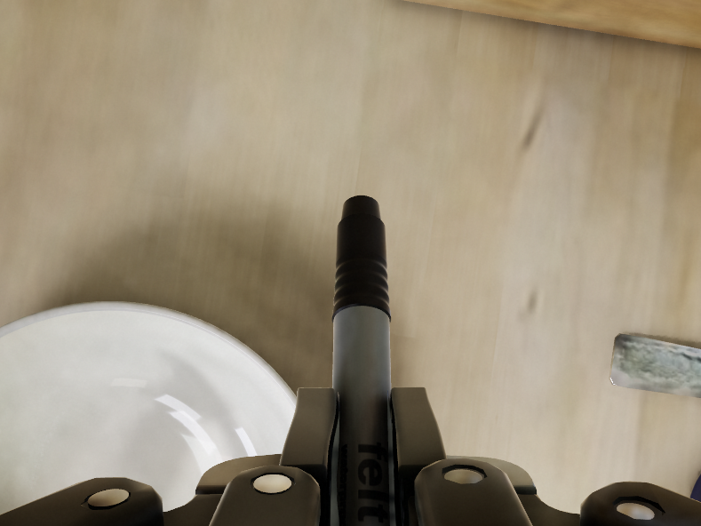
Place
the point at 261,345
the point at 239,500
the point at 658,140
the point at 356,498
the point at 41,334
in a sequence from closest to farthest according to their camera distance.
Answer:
1. the point at 239,500
2. the point at 356,498
3. the point at 41,334
4. the point at 261,345
5. the point at 658,140

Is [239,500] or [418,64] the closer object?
[239,500]

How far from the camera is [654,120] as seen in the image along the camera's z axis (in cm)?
30.2

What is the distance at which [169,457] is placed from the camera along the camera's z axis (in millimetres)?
267

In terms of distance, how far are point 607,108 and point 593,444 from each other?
14.0cm

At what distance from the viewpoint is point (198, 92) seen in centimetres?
27.8

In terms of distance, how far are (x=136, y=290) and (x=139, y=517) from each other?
20.5 centimetres

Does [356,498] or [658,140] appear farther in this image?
[658,140]

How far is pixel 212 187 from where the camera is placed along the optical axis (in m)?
0.278

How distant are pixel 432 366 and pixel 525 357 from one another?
0.129 feet

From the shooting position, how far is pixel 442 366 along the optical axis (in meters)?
0.289

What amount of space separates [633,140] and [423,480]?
0.254m

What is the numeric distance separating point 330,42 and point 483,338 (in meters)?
0.135

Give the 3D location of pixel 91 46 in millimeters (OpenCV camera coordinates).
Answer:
(-100, -84, 273)

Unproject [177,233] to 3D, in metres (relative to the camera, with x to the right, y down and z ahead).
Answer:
(-0.067, -0.012, 0.276)

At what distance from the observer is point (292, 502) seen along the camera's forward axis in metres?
0.083

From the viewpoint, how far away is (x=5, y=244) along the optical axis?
268 millimetres

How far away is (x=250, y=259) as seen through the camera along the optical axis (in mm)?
280

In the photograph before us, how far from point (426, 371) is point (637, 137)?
0.438 feet

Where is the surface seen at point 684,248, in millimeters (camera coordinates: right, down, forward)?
(142, -6, 303)

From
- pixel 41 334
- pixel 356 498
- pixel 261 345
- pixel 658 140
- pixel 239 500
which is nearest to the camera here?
pixel 239 500

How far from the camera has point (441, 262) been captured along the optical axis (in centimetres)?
28.9

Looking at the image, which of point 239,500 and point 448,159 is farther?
point 448,159
